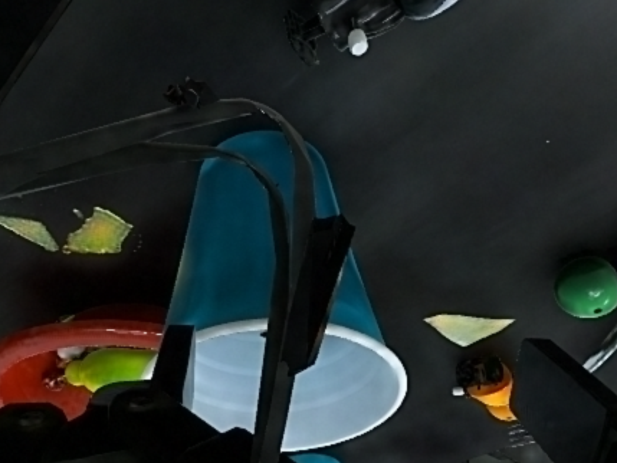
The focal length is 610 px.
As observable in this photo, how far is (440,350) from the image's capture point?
0.43 metres

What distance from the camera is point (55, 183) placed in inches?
2.61

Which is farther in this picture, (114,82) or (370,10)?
(114,82)

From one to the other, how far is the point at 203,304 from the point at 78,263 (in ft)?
0.53

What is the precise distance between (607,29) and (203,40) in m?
0.16

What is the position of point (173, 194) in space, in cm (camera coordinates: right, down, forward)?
(-6.8, -1.8, 30.1)

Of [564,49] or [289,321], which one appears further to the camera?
[564,49]

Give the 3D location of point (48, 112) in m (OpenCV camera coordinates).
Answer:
(-0.113, -0.051, 0.260)

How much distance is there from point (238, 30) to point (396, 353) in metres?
0.26

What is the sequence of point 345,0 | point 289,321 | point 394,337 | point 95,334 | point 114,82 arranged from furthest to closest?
1. point 394,337
2. point 95,334
3. point 114,82
4. point 345,0
5. point 289,321

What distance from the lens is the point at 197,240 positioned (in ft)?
0.77

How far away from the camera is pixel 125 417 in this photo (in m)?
0.10

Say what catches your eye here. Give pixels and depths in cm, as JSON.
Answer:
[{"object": "orange toy", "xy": [492, 374], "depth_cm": 42.0}]

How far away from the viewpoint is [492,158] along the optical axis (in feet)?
0.99

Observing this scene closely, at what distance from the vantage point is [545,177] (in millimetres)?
314

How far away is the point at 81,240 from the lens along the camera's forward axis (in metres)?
0.32

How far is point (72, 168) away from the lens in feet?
0.22

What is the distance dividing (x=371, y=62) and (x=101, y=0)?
0.354ft
